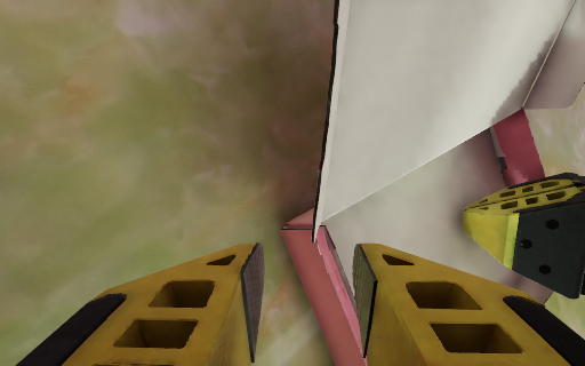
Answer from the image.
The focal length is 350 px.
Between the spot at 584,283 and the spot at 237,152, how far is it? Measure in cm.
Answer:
About 20.5cm, straight-line.
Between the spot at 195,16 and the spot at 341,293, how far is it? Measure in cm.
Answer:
About 14.2cm, straight-line.
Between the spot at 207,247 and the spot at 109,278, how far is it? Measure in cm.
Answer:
About 3.9cm, straight-line.
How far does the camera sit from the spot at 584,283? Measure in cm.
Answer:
The camera is 19.8cm from the spot at 584,283.
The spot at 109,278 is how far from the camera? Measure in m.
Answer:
It's 0.135m away.
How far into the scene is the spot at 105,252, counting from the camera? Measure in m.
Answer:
Roughly 0.135m from the viewpoint.
